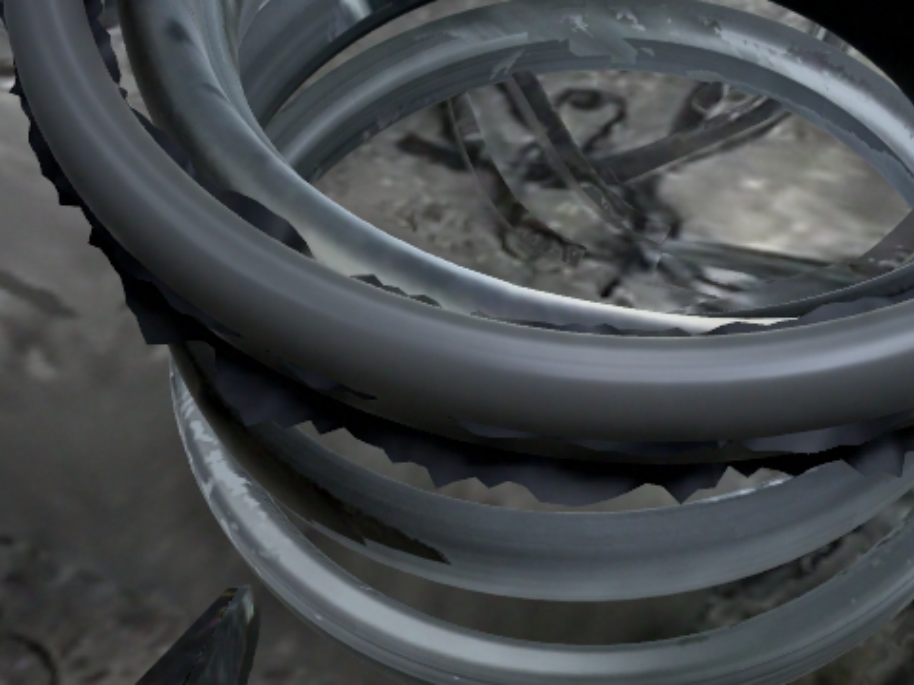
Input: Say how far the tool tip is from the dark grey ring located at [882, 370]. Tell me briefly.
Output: Around 4.7 cm, I'd say.
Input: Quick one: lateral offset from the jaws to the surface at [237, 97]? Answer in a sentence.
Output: My estimate is 9.5 cm left.
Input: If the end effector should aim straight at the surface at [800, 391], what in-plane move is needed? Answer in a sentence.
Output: Correction is 2.0 cm right and 0.3 cm up.
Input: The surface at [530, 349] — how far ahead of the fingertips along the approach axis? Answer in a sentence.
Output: That'd be 3.5 cm.
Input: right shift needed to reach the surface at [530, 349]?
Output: No
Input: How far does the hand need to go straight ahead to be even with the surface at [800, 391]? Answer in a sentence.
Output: It's 3.1 cm.
